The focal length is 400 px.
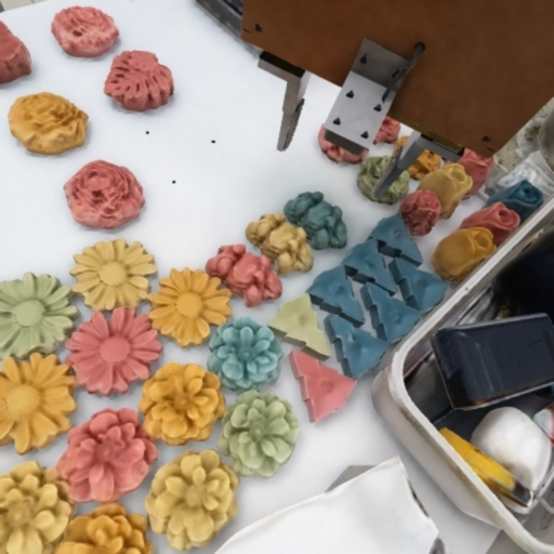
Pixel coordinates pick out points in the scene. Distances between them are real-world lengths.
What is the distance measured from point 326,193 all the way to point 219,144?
4.13 inches

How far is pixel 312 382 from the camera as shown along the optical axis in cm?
26.6

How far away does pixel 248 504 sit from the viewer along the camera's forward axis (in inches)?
9.54

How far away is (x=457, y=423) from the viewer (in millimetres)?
262

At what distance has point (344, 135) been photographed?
0.21m

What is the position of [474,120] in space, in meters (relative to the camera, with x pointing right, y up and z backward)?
(0.103, 0.081, -0.208)

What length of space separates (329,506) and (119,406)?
5.51 inches

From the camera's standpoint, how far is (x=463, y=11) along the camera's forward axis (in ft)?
0.56

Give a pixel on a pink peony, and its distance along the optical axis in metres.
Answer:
(77, 29), 0.352 metres

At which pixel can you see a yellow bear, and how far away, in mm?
(287, 245), 301 mm

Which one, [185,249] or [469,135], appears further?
[185,249]

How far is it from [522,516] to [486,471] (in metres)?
0.05

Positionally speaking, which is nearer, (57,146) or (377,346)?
(377,346)

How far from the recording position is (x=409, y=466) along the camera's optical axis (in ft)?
0.89

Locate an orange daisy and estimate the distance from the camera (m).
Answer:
[183,295], 0.280 m

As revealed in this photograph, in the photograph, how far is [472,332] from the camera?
8.20 inches

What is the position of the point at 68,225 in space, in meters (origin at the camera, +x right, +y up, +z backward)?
(-0.155, 0.038, -0.296)

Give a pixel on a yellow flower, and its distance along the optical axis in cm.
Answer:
(175, 504), 22.4 cm

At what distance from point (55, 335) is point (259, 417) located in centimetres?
13.8

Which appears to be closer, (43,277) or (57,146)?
(43,277)

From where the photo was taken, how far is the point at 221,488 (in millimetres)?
226

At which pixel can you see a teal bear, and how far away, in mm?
[326, 227], 318 mm

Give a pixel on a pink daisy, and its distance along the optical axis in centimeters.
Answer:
(102, 361), 25.2 centimeters
